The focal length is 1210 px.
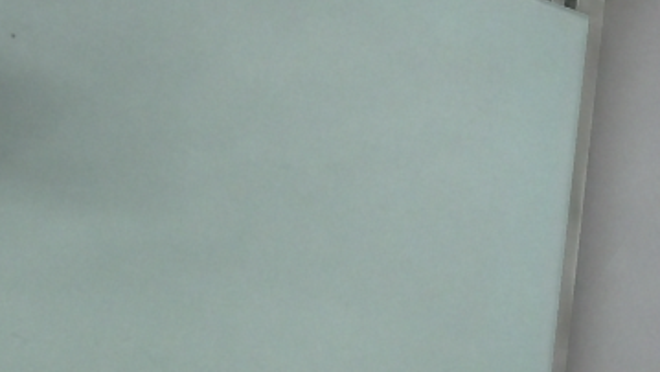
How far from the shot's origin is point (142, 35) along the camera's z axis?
65.8 centimetres

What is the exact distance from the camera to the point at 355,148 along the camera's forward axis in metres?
0.687

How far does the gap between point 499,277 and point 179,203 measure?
188mm

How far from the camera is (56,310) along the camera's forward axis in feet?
1.950

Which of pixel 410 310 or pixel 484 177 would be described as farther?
pixel 484 177

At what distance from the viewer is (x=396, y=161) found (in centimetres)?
69.5

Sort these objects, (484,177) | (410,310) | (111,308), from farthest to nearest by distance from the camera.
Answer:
1. (484,177)
2. (410,310)
3. (111,308)

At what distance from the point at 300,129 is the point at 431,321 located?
126 millimetres

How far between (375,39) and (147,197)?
175 millimetres

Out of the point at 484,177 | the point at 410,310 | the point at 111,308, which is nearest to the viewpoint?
the point at 111,308

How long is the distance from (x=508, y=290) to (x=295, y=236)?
0.128 metres

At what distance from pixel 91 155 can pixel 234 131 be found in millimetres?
83

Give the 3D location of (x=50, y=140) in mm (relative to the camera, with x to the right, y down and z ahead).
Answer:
(-146, -23, 619)

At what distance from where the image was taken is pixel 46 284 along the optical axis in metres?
0.596

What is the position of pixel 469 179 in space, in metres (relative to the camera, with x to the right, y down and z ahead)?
(0.080, -0.004, 0.709)

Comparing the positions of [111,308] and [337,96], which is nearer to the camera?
[111,308]

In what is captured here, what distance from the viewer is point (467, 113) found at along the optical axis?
723 mm

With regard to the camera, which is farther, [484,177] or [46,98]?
[484,177]

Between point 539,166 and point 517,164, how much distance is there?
1.5 cm

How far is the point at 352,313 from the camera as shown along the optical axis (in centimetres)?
65.6

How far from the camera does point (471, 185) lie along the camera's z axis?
2.325ft

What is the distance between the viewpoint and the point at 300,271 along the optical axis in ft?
2.138

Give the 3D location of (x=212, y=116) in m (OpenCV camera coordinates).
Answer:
(-0.064, -0.038, 0.659)
